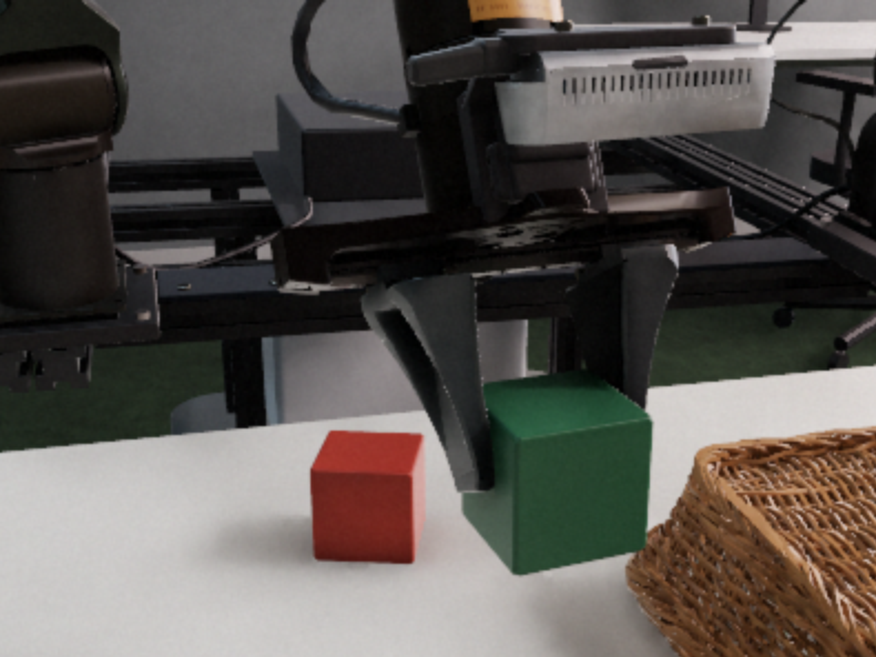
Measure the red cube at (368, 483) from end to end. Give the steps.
Physical size ≈ 6.8 cm
Edges: (368, 430), (368, 563)
Size in pixels = 563 - 430 = 133 px
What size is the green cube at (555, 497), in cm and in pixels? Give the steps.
Physical size ≈ 7.0 cm
Edges: (551, 570), (562, 373)
Size in pixels = √((562 - 551)² + (570 - 373)²) = 197 px
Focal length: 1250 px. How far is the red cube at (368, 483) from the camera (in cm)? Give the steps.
Distance from the camera = focal length · physical size / size in pixels = 1250 · 6.8 / 133 = 63.9 cm
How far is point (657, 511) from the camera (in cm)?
66.9
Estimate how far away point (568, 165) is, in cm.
40.0
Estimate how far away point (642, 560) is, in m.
0.576
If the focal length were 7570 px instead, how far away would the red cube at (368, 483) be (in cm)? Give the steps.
Distance from the camera = focal length · physical size / size in pixels = 7570 · 6.8 / 133 = 387.0 cm
